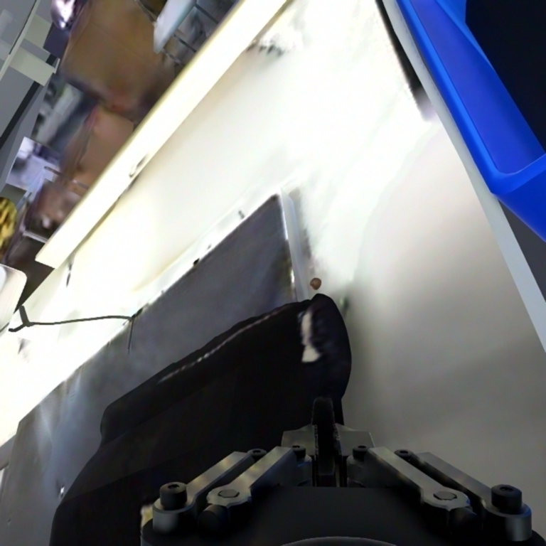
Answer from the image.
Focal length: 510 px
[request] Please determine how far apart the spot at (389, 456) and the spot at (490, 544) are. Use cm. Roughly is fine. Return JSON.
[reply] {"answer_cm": 4}
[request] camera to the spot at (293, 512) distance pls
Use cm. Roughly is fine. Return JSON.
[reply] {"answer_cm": 13}
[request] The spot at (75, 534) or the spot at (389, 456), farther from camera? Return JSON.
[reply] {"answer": "spot at (75, 534)"}
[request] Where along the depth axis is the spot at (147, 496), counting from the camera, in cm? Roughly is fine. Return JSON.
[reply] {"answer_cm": 30}
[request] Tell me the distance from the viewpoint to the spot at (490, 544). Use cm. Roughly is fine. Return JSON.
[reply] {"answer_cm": 11}
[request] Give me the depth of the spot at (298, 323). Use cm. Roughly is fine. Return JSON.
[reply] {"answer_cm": 29}
